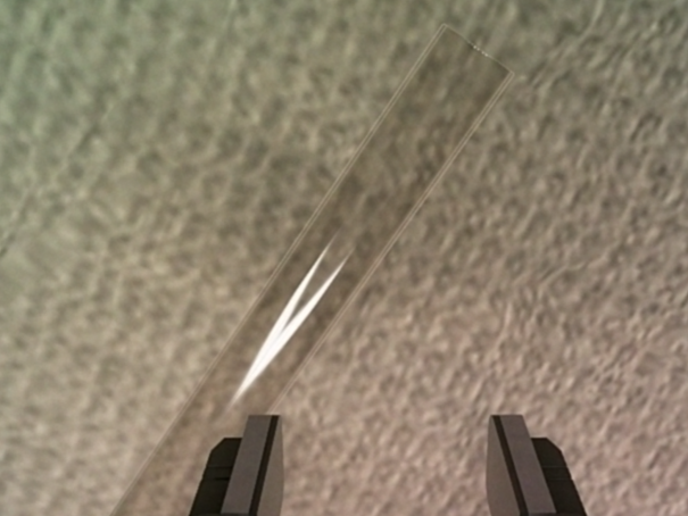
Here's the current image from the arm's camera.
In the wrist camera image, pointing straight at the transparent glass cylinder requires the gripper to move up.
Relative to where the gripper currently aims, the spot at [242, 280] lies 1.4 inches left and 1.0 inches up.
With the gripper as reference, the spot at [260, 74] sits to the left.
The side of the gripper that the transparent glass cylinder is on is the left.
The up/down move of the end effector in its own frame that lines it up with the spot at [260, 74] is 3.1 inches up.
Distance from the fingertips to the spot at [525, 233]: 2.7 inches.
